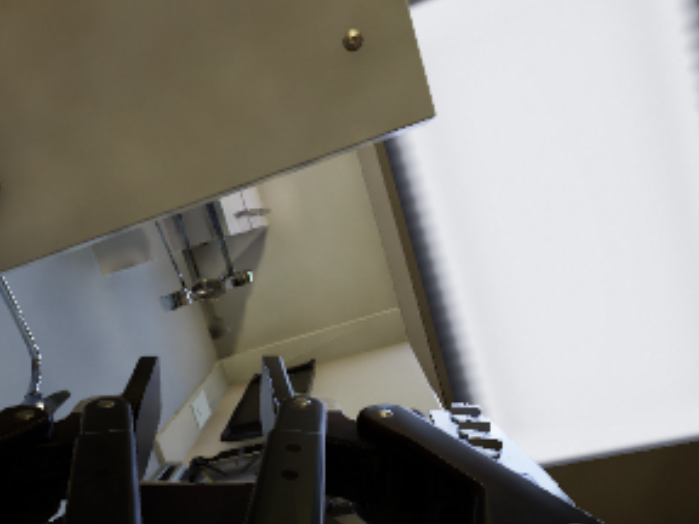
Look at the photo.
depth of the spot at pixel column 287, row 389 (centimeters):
13.8
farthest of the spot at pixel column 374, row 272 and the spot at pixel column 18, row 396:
spot at pixel column 374, row 272
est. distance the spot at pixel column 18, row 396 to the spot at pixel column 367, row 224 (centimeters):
122.9
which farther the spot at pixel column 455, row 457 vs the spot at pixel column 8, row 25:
spot at pixel column 8, row 25
